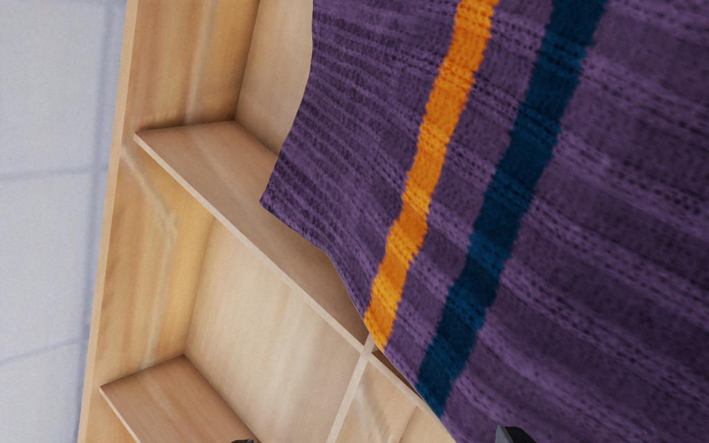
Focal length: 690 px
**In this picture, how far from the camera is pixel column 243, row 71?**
Approximately 227 millimeters

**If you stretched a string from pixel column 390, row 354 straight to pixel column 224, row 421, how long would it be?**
Approximately 150 millimeters

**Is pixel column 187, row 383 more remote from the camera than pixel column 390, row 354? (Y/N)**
Y

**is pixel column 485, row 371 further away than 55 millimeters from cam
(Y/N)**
Y

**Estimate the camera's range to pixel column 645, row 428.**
Approximately 99 millimeters

